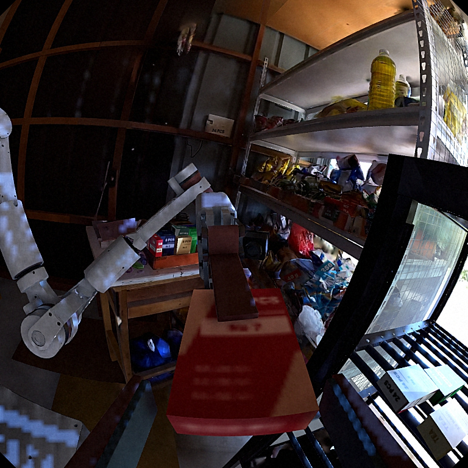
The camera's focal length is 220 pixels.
tool-frame planar gripper move to pixel x=240, y=289 ... 0.002 meters to the right, 0.030 meters up
hand lateral shift for pixel x=352, y=281 ... 0.142 meters to the right
sideways move to pixel x=80, y=296 ... 0.269 meters to the left
